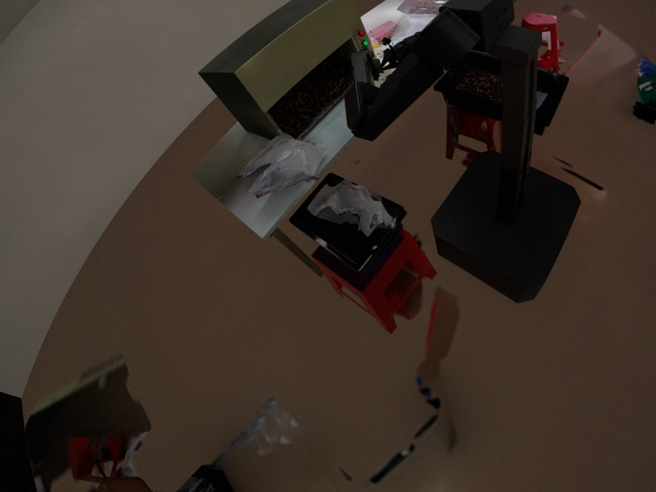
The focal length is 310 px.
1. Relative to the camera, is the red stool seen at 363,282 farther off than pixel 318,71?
no
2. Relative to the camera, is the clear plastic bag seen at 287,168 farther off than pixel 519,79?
yes
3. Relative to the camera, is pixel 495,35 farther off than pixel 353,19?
no
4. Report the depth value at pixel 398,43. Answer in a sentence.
It's roughly 106.2 cm from the lens.
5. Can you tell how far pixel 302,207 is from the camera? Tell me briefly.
About 124.9 cm.
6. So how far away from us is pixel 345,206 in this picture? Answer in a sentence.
Its depth is about 111.3 cm.
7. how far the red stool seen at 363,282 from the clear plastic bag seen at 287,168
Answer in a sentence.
They're about 50.4 cm apart.
